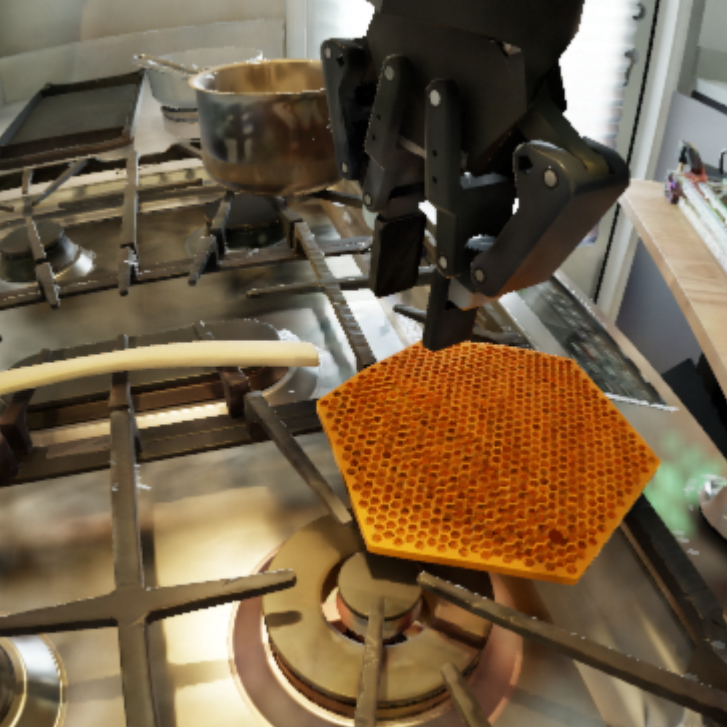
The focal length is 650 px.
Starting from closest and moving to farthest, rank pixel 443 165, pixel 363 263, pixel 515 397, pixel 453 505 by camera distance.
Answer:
pixel 443 165 → pixel 453 505 → pixel 515 397 → pixel 363 263

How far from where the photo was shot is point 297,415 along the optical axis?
1.306ft

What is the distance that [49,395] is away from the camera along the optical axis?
430 millimetres

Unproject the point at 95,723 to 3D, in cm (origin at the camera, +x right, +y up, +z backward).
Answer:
(-13.8, -18.1, -27.5)

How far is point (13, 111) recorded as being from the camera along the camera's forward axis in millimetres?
1136

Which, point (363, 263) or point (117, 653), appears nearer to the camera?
point (117, 653)

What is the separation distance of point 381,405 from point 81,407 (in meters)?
0.23

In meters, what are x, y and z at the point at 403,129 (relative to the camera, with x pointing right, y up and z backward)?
(0.014, 0.083, -0.219)

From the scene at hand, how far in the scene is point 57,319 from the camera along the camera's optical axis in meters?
0.57

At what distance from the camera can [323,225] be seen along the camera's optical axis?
72.5 centimetres

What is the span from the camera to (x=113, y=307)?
0.58 meters

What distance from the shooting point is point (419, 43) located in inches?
7.63

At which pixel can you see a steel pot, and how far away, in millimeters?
(263, 105), 530 millimeters

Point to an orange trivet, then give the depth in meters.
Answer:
(499,445), 0.335 meters

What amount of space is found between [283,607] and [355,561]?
0.139ft

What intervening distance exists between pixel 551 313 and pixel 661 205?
41.7cm

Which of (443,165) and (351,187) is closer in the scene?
(443,165)

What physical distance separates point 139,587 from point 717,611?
0.27m

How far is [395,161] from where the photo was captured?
0.753 ft
